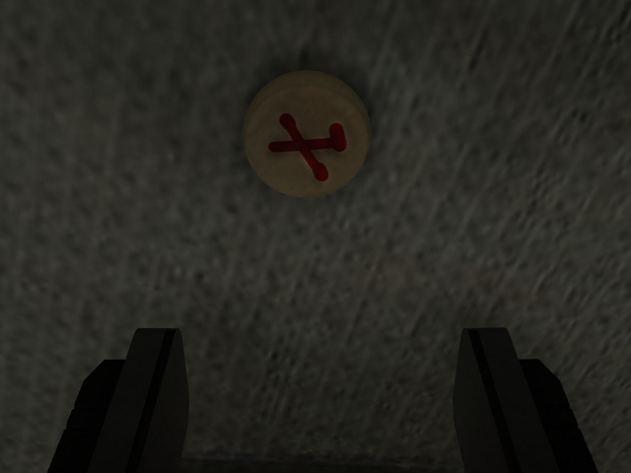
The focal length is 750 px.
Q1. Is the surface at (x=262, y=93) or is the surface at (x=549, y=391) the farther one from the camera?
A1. The surface at (x=262, y=93).

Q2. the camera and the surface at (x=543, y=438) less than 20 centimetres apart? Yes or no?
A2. Yes.

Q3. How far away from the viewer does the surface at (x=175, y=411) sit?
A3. About 12.4 centimetres.

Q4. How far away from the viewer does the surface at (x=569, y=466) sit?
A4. About 10.4 centimetres.

